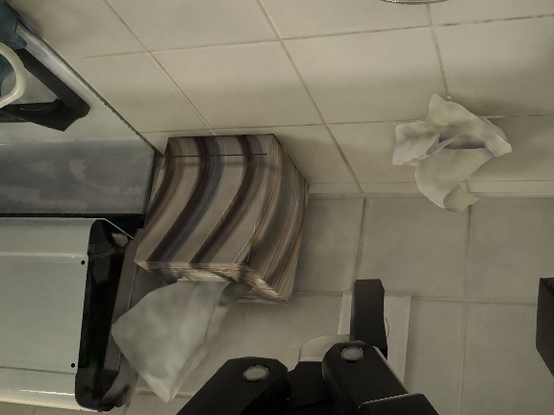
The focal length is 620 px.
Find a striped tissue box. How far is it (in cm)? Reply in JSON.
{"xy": [248, 236], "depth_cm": 52.2}
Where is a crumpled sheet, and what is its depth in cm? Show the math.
Position in the image: (464, 150)
Opposite edges: (419, 190), (471, 113)
Span in pixels = sqrt((471 - 419)**2 + (190 - 113)**2) = 93 px
True span ~ 7.5 cm
Distance from the camera = focal length * true span / span in pixels = 620 * 7.5 / 93 = 50.0 cm
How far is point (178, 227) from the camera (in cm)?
54.7
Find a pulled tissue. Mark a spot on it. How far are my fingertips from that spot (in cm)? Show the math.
Where the fingertips would meet: pixel (457, 307), depth ~ 16.7 cm
Pulled tissue: pixel (161, 339), depth ~ 56.0 cm
Ahead = object depth - fingertip depth = 56.0 - 16.7 = 39.3 cm
Right of the fingertips ~ -19.8 cm
Down from the fingertips ~ 9.3 cm
Total distance = sqrt(ahead**2 + right**2 + down**2) = sqrt(39.3**2 + (-19.8)**2 + 9.3**2) = 45.0 cm
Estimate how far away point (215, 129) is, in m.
0.572
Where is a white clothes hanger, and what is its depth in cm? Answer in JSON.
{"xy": [6, 52], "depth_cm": 42.8}
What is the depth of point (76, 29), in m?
0.464
